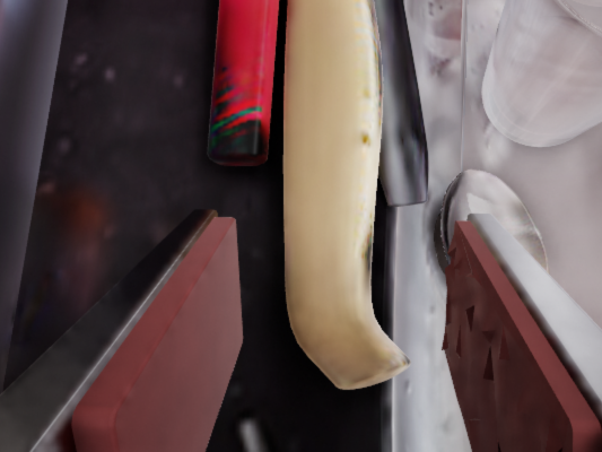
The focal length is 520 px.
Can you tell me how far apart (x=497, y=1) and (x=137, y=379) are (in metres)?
0.255

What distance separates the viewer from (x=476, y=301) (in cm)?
6.0

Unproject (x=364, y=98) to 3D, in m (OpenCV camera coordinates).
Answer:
(0.011, -0.023, 0.093)

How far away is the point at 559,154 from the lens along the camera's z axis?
0.224 m

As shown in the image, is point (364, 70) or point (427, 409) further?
point (427, 409)

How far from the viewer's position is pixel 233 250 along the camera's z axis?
75 mm

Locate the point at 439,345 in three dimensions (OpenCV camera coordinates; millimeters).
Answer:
(57, 49, 210)

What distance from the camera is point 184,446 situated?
5.4cm

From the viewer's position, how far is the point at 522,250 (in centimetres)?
6.1

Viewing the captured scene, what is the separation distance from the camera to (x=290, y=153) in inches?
3.84

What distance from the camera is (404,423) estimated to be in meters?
0.192

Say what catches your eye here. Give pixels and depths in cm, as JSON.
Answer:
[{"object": "beige handled knife", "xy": [343, 97], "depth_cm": 9.3}, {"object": "red handled spoon", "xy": [254, 70], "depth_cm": 10.2}]

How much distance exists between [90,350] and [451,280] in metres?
0.049

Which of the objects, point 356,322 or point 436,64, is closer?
point 356,322

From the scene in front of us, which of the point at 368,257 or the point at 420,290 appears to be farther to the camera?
the point at 420,290

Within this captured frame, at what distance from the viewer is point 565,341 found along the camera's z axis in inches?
1.69

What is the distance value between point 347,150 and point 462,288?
0.115 ft

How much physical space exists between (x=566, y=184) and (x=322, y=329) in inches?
6.95
